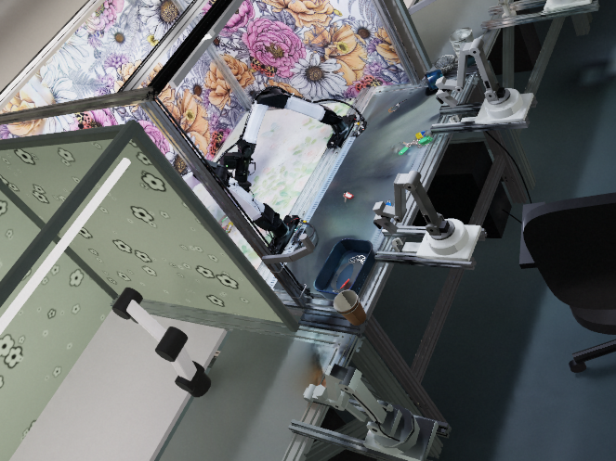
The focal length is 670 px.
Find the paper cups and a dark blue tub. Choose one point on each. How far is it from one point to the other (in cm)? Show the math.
Paper cups: at (346, 305), depth ~ 220.7 cm
Dark blue tub: at (322, 281), depth ~ 236.4 cm
Difference across the image ~ 8.4 cm
Depth difference = 236.4 - 220.7 = 15.7 cm
Total distance = sqrt(difference across the image**2 + depth difference**2) = sqrt(8.4**2 + 15.7**2) = 17.8 cm
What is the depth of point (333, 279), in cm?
237.9
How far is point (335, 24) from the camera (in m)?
2.95
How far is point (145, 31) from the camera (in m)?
3.18
